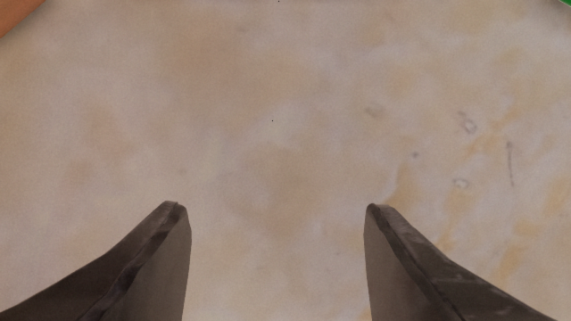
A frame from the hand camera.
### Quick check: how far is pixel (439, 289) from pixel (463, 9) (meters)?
0.19 meters

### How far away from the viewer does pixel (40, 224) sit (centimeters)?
27 centimeters

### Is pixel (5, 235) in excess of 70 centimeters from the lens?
Nope

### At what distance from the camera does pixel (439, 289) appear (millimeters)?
93 millimeters

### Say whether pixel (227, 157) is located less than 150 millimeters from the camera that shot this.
Nope

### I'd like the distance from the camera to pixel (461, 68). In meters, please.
0.26 meters

